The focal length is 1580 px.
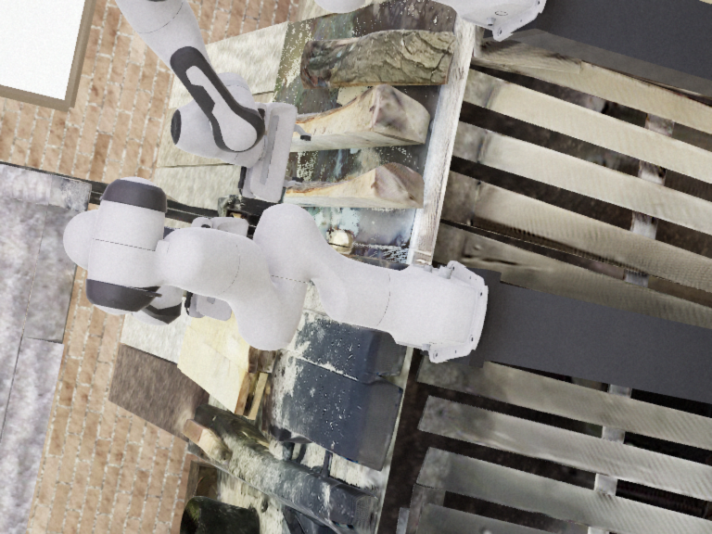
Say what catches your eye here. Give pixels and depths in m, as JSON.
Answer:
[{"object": "wooden slatted pallet", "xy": [489, 148], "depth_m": 3.212}, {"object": "short wooden block", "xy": [197, 428], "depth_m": 3.806}, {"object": "pale wooden plank", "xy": [400, 180], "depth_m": 3.096}, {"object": "bark covered wooden slab", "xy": [434, 50], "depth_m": 3.152}]

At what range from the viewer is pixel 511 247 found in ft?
10.627

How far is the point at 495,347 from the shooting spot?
111.79 inches

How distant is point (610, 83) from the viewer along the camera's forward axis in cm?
331.0

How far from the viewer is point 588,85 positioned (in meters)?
3.292

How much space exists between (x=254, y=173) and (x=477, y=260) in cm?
48.7

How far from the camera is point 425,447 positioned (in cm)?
335.0

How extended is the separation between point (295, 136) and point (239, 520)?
0.866 m

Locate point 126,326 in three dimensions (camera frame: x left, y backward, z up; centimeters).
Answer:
(72.4, -497.9, -18.9)

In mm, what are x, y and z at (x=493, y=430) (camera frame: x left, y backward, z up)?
(-282, -3232, -335)

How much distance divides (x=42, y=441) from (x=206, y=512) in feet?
2.148

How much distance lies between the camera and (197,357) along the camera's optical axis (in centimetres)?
396.5

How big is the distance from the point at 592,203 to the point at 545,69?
37.1 cm

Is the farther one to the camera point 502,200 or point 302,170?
point 302,170

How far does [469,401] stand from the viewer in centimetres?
338.5

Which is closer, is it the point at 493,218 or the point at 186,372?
the point at 493,218

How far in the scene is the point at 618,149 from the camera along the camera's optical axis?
3.318 m

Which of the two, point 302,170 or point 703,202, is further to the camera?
point 302,170
